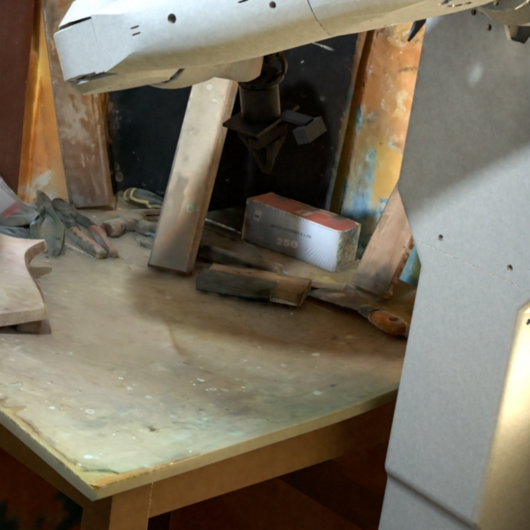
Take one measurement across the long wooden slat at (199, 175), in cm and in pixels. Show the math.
True size ≈ 7.0 cm
Endpoints: (171, 168), (215, 179)
Apparent size = √((215 - 171)² + (179 - 168)²) = 45 px
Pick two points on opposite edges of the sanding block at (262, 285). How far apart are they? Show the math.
True size ≈ 16.4 cm
Endpoints: (198, 274), (307, 294)
Apparent size = √((307 - 198)² + (294 - 274)²) = 111 px
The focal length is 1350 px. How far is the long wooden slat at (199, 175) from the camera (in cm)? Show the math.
Depth = focal length · true size / apparent size = 1350 · 7.0 / 45 = 210.0 cm
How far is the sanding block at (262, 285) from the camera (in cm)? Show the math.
Depth = focal length · true size / apparent size = 1350 · 16.4 / 111 = 199.5 cm
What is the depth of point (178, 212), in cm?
205.9
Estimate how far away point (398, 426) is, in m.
1.62
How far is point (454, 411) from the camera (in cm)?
154.9
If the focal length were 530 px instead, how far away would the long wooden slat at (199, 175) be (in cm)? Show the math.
Depth = focal length · true size / apparent size = 530 · 7.0 / 45 = 82.4 cm
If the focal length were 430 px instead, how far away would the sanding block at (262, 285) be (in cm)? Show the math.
Depth = focal length · true size / apparent size = 430 · 16.4 / 111 = 63.5 cm
